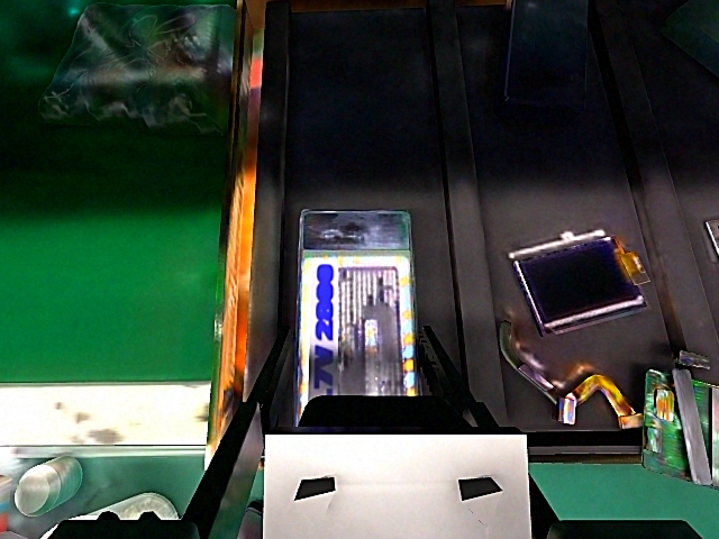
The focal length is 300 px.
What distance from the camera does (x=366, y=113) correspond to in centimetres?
22.6

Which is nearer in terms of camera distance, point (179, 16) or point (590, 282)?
point (590, 282)

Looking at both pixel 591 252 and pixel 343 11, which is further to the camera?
pixel 343 11

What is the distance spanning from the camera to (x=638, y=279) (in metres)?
0.198

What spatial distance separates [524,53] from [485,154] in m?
0.076

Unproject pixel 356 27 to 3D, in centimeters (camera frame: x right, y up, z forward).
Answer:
(-0.4, 19.8, 24.5)

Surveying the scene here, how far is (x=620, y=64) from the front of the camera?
0.754 feet

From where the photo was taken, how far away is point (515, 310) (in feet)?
0.640

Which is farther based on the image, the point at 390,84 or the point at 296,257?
the point at 390,84

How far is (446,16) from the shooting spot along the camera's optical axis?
0.779ft

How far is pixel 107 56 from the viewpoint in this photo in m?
0.272

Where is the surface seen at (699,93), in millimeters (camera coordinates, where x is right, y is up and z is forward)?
(252, 131, 236)

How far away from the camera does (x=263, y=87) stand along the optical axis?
21.9 cm

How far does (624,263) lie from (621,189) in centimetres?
5.6

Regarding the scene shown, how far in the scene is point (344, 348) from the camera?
0.137m

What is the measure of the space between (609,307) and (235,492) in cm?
22.4

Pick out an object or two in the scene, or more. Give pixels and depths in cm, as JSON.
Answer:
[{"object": "small black display screen", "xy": [584, 277], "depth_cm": 19.7}, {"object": "circuit board", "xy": [688, 448], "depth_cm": 16.7}, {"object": "black phone", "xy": [528, 47], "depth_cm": 22.0}, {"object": "short cylinder", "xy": [39, 484], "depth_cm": 19.6}, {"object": "orange flex cable", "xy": [628, 419], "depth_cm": 17.6}, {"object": "clear bag", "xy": [148, 76], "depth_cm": 27.6}]

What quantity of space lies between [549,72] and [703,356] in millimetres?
200
